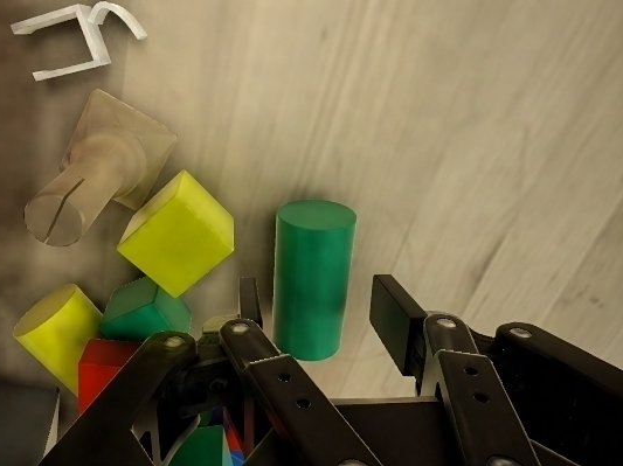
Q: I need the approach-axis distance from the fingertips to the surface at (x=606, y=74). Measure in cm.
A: 0.7 centimeters
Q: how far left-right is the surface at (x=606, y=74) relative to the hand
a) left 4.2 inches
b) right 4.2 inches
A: b
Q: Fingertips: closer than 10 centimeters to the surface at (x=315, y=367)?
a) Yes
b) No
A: a
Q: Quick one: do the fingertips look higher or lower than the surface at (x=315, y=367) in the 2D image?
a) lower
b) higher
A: b
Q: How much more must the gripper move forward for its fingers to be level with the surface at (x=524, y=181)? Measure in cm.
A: 1.2 centimeters
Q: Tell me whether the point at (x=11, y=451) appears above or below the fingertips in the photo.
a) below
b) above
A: a
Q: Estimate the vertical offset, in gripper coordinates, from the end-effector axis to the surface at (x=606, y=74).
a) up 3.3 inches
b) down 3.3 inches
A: a
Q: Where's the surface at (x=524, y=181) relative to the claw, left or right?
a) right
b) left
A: a
